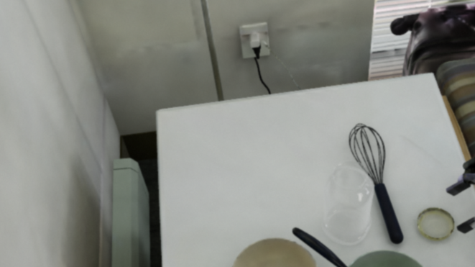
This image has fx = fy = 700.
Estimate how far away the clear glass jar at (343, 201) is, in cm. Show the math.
Actual span ≈ 8.1 cm
Edges: (324, 200), (371, 204)
Apparent span = √((371 − 324)² + (204 − 200)²) = 47 px
Distance = focal length × actual span / apparent span = 700 × 8.1 / 47 = 120.6 cm
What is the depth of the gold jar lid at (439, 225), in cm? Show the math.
Actual span ≈ 6.7 cm
Edges: (418, 215), (452, 232)
Apparent span = √((452 − 418)² + (232 − 215)²) = 38 px
Distance = focal length × actual span / apparent span = 700 × 6.7 / 38 = 123.4 cm
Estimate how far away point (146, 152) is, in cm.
227.7
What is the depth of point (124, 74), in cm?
198.5
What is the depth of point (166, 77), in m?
2.01
